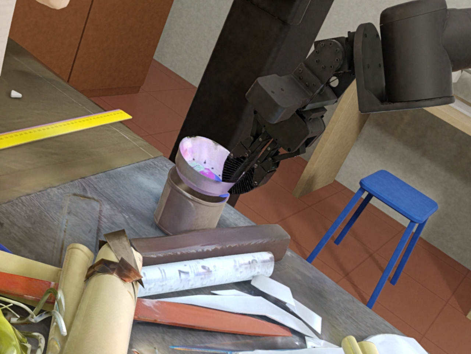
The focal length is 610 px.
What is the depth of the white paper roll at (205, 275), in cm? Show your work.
True span ≈ 3.7 cm
Endpoints: (202, 258), (207, 286)
Span in the image = √((207 − 202)² + (286 − 258)²) = 28 px
Depth = focal length × true span ÷ span in the image = 610 × 3.7 ÷ 28 = 80.6 cm
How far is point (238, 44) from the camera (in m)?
1.293
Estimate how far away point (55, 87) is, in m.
1.182
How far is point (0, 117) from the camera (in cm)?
99.7
